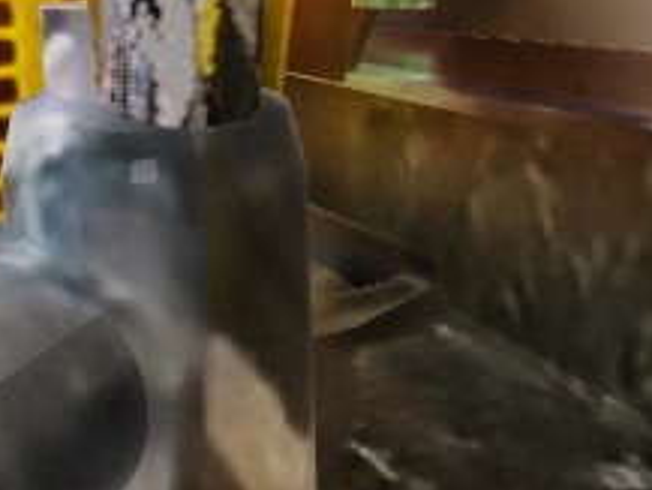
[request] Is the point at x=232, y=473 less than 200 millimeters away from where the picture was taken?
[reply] yep
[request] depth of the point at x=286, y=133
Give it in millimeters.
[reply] It's about 111 millimeters away.
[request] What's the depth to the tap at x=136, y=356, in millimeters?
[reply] Roughly 104 millimeters from the viewpoint.
